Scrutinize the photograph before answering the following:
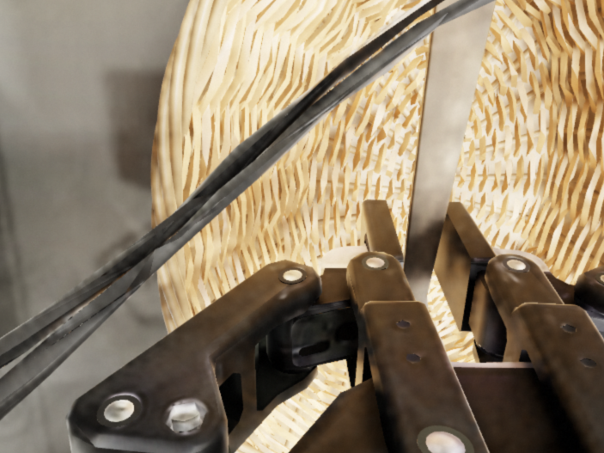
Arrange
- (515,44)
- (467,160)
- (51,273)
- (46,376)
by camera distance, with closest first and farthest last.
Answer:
1. (46,376)
2. (515,44)
3. (467,160)
4. (51,273)

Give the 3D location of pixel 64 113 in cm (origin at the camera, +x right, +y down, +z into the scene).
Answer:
(-8.0, -3.8, 19.4)

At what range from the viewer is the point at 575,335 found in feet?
0.314

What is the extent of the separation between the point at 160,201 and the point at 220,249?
0.104 feet

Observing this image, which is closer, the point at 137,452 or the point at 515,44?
the point at 137,452

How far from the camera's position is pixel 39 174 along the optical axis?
0.206 meters

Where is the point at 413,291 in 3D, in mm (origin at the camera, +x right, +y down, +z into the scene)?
(34, 20, 172)

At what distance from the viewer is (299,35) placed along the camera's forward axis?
15.5 cm

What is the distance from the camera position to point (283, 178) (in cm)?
18.7

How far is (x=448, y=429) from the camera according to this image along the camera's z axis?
0.249 ft

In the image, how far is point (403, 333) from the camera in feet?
0.312

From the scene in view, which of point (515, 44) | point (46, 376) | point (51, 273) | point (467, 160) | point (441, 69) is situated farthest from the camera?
point (51, 273)

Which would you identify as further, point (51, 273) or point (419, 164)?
point (51, 273)

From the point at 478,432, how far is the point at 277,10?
104 millimetres

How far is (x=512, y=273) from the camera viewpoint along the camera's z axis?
0.402 feet

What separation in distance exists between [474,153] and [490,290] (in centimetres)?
8.2

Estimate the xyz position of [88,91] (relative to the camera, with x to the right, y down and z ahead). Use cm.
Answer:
(-7.0, -4.4, 18.9)

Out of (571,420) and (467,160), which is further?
(467,160)

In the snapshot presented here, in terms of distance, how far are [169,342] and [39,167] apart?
0.133 meters

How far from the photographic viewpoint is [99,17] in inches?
6.98

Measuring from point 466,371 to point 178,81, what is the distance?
83mm

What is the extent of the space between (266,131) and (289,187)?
0.344 ft

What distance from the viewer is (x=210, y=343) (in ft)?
0.323
